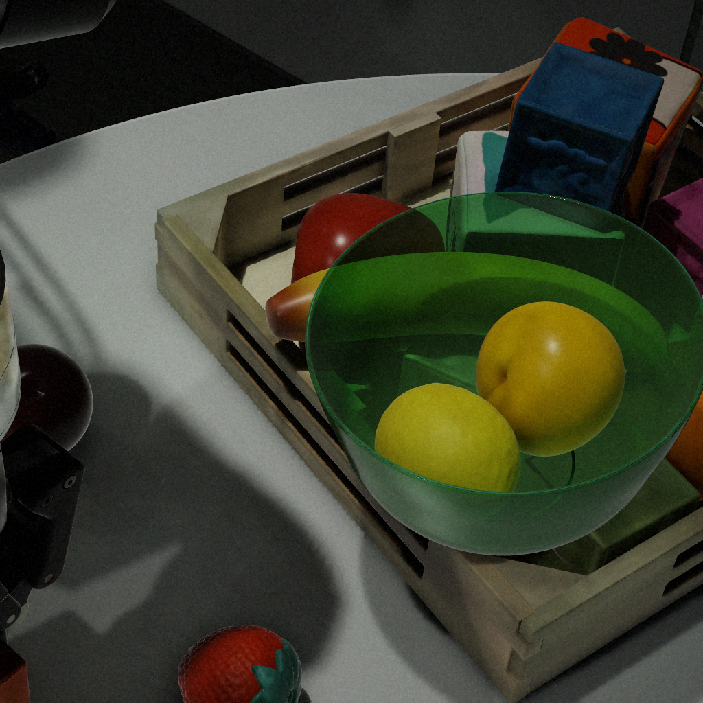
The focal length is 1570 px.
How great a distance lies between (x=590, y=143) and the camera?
2.273 feet

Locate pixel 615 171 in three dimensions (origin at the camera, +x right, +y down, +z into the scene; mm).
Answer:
(117, -79, 692)

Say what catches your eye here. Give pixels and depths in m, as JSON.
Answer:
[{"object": "yellow orange fruit", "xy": [557, 352], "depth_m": 0.607}, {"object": "blue block", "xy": [596, 150], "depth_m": 0.693}]

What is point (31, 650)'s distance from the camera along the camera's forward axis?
640 millimetres

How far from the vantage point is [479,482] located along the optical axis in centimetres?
59.4

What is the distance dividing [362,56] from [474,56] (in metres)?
0.18

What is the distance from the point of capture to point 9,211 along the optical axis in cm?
81.7

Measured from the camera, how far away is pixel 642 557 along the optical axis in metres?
0.63

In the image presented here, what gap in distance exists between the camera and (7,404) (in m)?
0.43

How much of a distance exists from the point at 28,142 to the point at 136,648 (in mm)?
395

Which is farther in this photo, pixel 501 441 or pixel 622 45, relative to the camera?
pixel 622 45

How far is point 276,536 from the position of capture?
68.8 cm

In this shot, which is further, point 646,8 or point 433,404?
point 646,8

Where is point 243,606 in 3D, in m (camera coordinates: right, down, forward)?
(-0.046, 0.108, 0.662)

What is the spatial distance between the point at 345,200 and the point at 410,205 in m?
0.12

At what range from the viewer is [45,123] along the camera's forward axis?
1998 millimetres

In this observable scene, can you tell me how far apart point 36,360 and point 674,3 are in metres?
1.13

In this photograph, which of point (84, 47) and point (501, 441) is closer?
point (501, 441)
